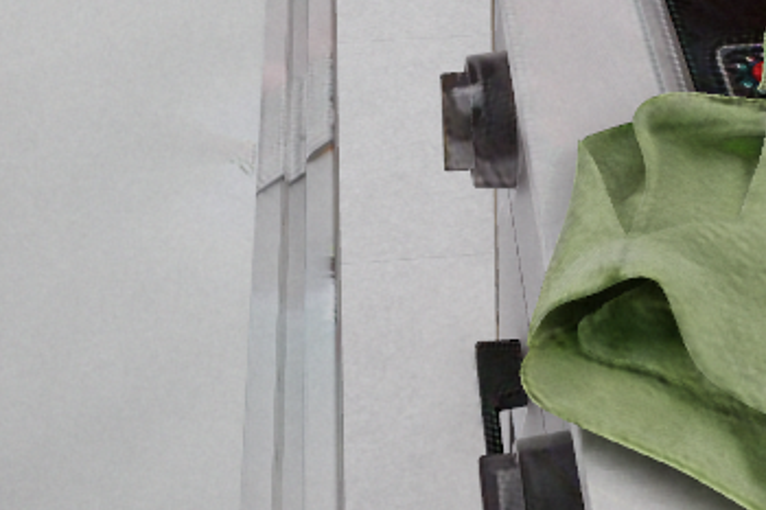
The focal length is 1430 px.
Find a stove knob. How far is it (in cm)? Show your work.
Pixel: (480, 84)
Endpoints: (476, 54), (481, 187)
Size in the image = sqrt((481 - 476)**2 + (187 - 54)**2) = 133 px
Actual size ~ 4.6 cm
Distance from the camera = focal length * actual size / size in the image = 1430 * 4.6 / 133 = 49.5 cm
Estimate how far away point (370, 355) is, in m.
1.051
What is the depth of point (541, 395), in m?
0.330
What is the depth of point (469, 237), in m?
1.150
